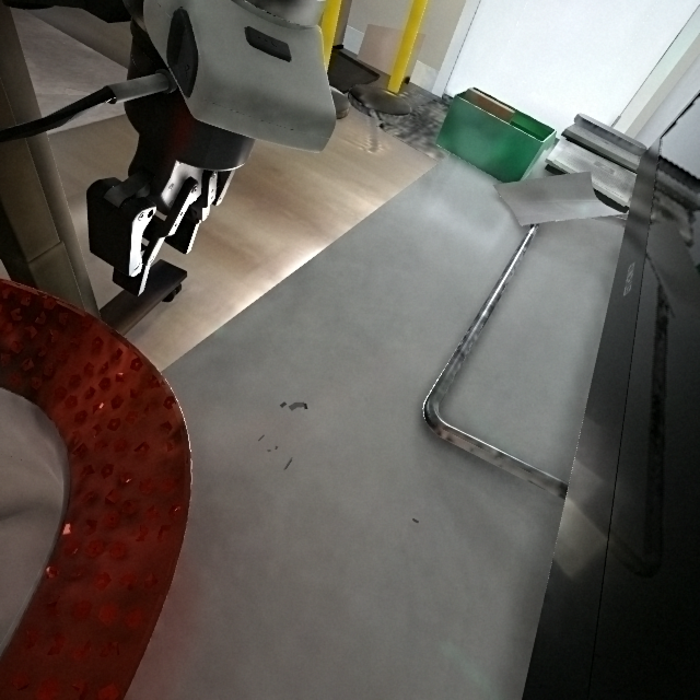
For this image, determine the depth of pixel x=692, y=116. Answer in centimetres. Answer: 57.8 cm.
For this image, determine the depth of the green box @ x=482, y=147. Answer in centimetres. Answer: 60.5 cm.
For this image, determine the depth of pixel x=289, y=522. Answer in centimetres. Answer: 24.6 cm.
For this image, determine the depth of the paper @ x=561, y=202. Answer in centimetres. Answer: 59.0 cm.
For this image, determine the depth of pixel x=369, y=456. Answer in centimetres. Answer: 28.6 cm.
